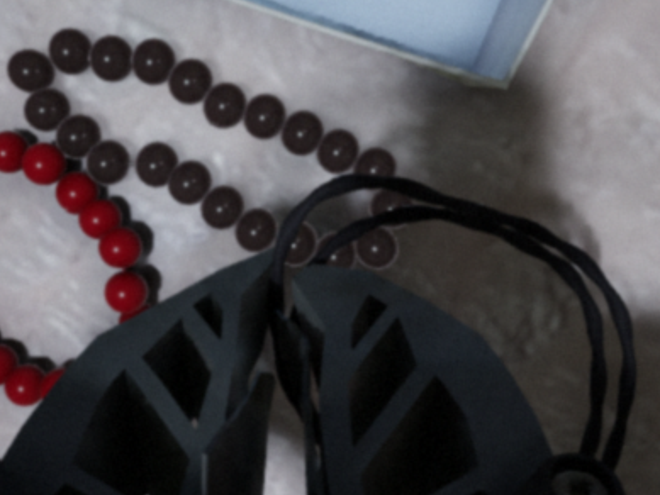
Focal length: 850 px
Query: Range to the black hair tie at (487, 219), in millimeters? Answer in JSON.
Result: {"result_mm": 135}
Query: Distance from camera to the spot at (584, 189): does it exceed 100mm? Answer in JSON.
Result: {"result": true}
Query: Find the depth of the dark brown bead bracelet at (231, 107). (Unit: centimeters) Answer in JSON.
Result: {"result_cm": 18.6}
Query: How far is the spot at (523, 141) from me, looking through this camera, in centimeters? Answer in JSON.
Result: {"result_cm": 19.7}
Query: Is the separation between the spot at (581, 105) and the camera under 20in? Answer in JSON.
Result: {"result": true}
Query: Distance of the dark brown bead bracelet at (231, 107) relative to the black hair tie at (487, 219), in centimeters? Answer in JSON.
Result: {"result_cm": 7.4}
